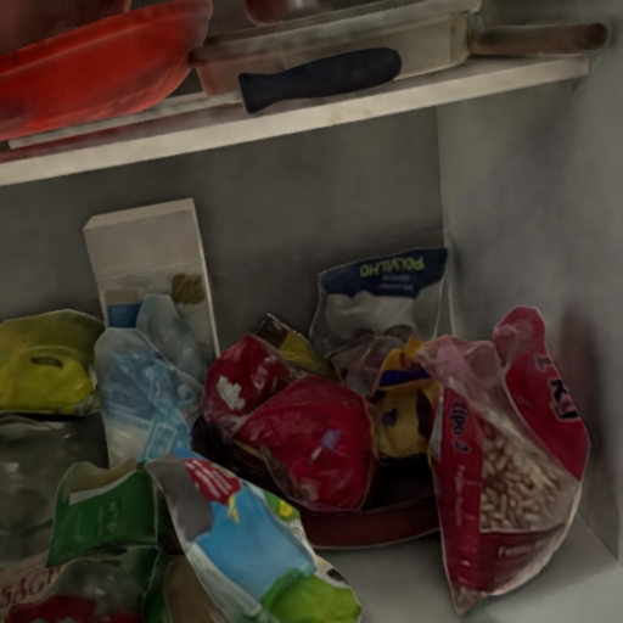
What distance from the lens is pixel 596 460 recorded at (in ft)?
1.771

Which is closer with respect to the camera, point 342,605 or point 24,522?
point 342,605

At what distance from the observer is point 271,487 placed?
690 millimetres

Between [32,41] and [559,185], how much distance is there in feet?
1.277

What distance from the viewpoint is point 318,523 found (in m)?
0.581

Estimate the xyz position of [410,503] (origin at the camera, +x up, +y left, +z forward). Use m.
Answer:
(-0.152, -0.078, 0.570)

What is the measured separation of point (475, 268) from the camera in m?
0.740

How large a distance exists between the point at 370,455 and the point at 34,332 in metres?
0.372

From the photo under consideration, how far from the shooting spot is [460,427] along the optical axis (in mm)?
520

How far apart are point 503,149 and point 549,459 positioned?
10.58 inches

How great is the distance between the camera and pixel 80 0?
19.70 inches

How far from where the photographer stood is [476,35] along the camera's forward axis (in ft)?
1.936

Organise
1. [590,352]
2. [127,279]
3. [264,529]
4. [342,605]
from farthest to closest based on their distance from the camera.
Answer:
[127,279] → [590,352] → [342,605] → [264,529]

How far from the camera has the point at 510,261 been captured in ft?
2.108

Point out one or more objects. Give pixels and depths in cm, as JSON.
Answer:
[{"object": "red crumpled bag", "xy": [315, 470], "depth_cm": 60.6}, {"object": "dark handled screwdriver", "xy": [346, 67], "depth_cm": 45.0}]

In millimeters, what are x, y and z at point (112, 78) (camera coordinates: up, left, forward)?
(152, 129, 469)

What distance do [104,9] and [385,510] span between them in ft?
1.404

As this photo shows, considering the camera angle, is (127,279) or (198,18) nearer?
(198,18)
